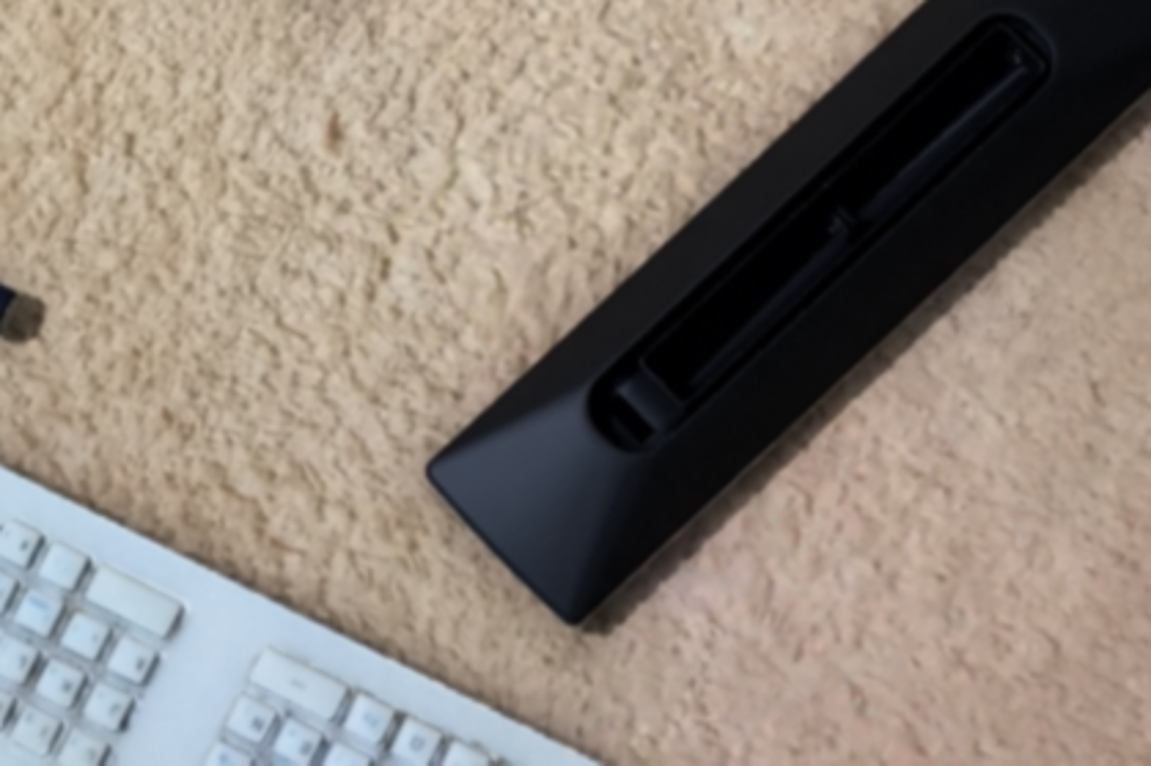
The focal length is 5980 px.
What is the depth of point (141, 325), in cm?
119.5
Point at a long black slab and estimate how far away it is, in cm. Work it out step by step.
Pixel: (852, 185)
Edges: (748, 165), (900, 326)
Apparent span = √((900 − 748)² + (326 − 165)²) = 221 px
True span ≈ 4.4 cm
Depth = focal length × true span / apparent span = 5980 × 4.4 / 221 = 119.1 cm
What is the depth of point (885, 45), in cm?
118.6
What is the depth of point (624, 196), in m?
1.192
